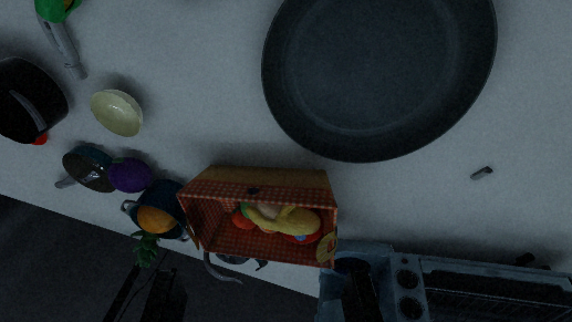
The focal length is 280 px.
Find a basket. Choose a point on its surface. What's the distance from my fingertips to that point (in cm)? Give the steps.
Where the fingertips would meet: pixel (263, 271), depth ~ 11.5 cm
Basket: pixel (250, 189), depth ~ 45.4 cm
Ahead = object depth - fingertip depth = 45.4 - 11.5 = 33.9 cm
Right of the fingertips ~ -2.8 cm
Down from the fingertips ~ -3.3 cm
Distance = sqrt(ahead**2 + right**2 + down**2) = sqrt(33.9**2 + (-2.8)**2 + (-3.3)**2) = 34.2 cm
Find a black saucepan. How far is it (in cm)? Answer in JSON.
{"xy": [0, 85], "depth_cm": 38.8}
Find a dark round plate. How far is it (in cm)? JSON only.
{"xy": [364, 55], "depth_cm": 34.1}
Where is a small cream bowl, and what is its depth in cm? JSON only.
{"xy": [115, 106], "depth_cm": 47.2}
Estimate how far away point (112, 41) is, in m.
0.396
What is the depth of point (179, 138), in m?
0.505
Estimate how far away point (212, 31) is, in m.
0.360
